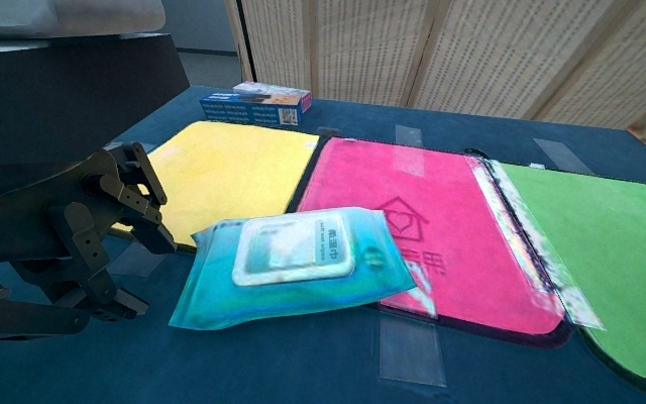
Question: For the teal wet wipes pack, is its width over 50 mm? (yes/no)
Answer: Yes.

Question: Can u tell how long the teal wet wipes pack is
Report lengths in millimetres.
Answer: 206

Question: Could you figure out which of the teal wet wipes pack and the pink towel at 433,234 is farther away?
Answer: pink towel

